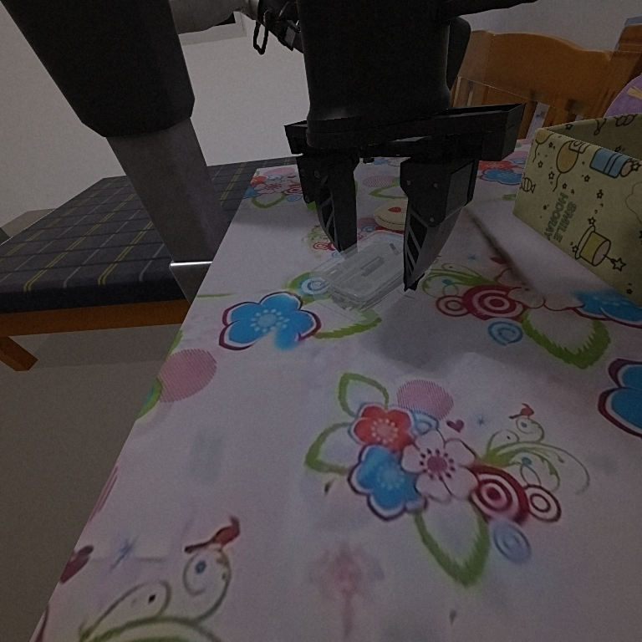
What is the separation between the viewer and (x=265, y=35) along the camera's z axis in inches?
24.99

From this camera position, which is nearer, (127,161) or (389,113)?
(389,113)

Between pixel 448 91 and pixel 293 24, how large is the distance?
719mm

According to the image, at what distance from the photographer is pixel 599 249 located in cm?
27.4

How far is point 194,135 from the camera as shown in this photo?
47.8cm

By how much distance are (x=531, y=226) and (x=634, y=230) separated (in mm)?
121

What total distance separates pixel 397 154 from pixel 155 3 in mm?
445

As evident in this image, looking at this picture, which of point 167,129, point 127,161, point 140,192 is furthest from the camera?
point 140,192

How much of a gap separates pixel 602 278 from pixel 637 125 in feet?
0.664

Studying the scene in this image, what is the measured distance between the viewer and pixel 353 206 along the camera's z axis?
0.223 m

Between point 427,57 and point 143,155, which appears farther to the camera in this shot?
point 143,155

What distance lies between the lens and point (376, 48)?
4.68 inches

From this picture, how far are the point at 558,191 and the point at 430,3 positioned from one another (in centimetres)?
28.4

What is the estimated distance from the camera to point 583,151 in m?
0.271

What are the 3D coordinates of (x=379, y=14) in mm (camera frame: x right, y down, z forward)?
(23, -121, 113)

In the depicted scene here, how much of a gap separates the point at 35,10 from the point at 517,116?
0.490 meters

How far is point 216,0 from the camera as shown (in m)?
0.611

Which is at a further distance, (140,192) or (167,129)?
(140,192)

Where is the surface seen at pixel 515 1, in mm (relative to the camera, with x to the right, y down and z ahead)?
(72, -118, 105)

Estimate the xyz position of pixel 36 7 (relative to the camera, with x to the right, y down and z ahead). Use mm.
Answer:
(-300, -331, 300)

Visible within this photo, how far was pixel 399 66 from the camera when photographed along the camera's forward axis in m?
0.123

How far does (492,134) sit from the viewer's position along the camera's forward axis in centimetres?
12.2

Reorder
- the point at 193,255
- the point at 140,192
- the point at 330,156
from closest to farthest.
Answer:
the point at 330,156, the point at 140,192, the point at 193,255
